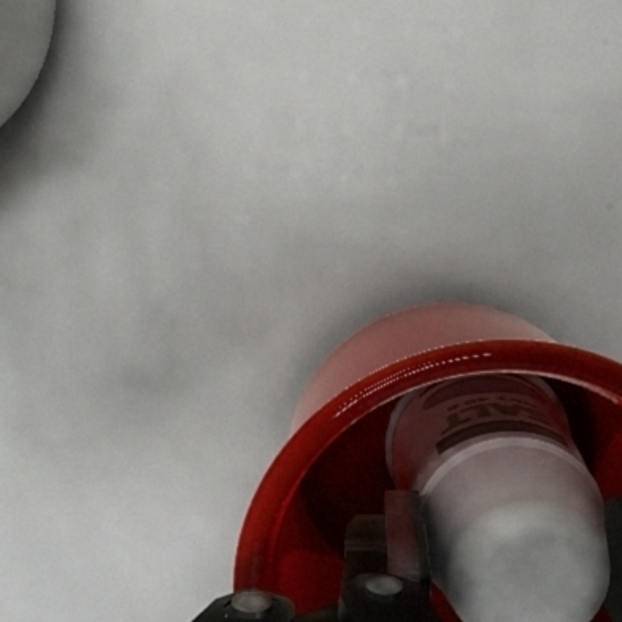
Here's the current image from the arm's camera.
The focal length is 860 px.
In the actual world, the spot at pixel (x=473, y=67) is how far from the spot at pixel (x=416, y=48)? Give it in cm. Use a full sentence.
The direct distance between the spot at pixel (x=473, y=67) and the spot at pixel (x=416, y=48) works out to 1.4 centimetres.
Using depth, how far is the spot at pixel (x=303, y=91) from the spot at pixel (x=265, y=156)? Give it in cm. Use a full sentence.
The vector from the spot at pixel (x=303, y=91) to the spot at pixel (x=265, y=156) has a length of 1.8 centimetres.
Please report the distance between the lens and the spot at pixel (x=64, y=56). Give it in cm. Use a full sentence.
The camera depth at the spot at pixel (x=64, y=56) is 21.3 centimetres.
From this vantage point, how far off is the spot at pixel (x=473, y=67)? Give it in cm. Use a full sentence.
The spot at pixel (x=473, y=67) has a depth from the camera of 20.9 centimetres.
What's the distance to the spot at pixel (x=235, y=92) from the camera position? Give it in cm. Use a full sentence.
The spot at pixel (x=235, y=92) appears at a camera distance of 21.2 centimetres.
